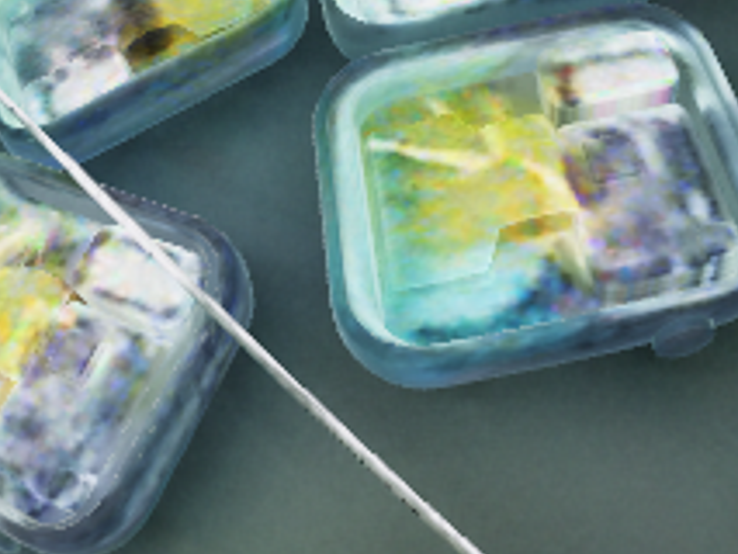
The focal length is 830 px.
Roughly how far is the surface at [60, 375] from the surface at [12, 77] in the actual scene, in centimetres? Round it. ~4 cm
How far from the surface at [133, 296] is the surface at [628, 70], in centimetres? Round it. ~6 cm
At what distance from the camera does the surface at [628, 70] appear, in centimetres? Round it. ~8 cm
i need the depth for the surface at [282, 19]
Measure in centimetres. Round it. ~9 cm
